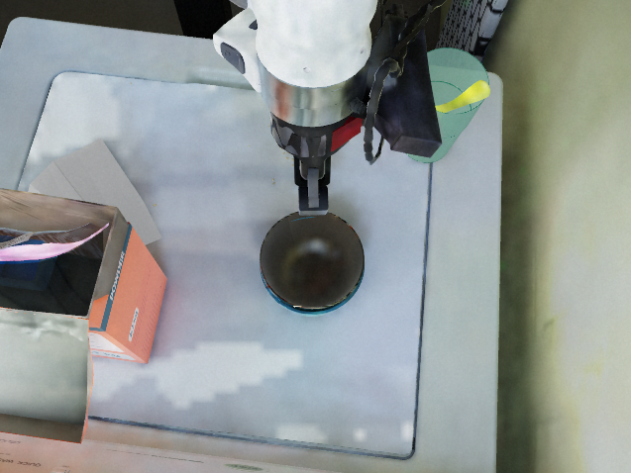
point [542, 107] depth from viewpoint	0.846 m.
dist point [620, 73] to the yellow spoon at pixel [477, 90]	0.140 m.
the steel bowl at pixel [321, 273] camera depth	0.751 m.
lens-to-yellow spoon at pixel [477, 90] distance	0.687 m.
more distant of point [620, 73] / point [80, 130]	Point [80, 130].
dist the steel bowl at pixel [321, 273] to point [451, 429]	0.230 m.
